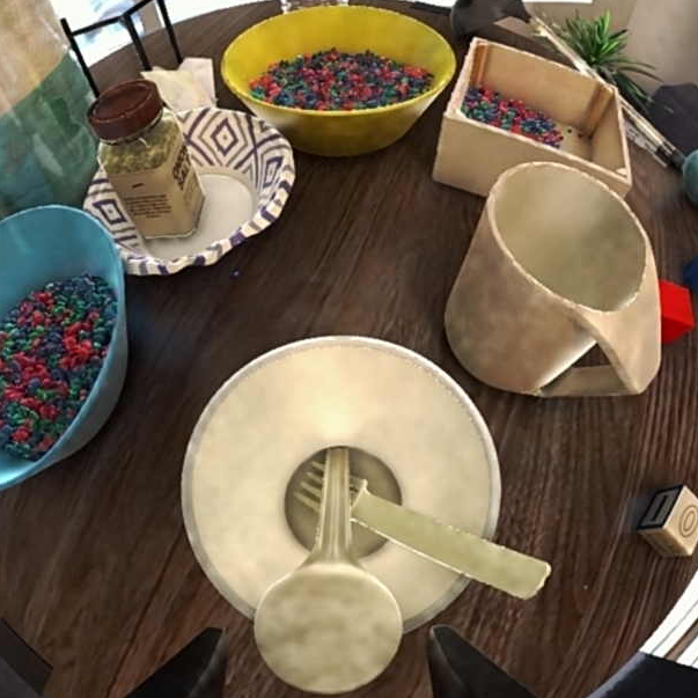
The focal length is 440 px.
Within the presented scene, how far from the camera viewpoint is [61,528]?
20.6 cm

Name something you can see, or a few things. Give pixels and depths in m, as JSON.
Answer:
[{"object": "cream fork", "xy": [522, 581], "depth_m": 0.083}, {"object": "cream spoon", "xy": [324, 608], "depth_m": 0.092}, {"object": "blue bowl", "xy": [24, 316], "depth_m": 0.242}, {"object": "cream container", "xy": [529, 289], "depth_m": 0.153}, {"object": "yellow bowl", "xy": [333, 72], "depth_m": 0.326}]

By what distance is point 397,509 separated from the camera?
13.6cm

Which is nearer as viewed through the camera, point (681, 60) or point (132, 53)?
point (132, 53)

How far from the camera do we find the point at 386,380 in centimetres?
14.5

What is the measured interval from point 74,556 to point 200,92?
1.226 ft

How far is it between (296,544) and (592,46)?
1.377 m

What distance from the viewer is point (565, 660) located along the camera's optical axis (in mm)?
180

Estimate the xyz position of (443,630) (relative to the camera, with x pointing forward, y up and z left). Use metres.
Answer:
(0.085, -0.064, -0.023)

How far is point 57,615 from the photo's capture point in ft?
0.606

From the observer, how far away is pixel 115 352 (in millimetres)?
181

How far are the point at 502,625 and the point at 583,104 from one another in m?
0.393

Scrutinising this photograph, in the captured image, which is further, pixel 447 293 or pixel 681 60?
pixel 681 60

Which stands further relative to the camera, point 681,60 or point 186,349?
point 681,60

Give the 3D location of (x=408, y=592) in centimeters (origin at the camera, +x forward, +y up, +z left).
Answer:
(12.2, -7.6, -1.9)

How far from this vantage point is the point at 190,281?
0.270 metres

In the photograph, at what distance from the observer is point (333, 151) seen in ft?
0.962

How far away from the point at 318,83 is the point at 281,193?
14.4cm
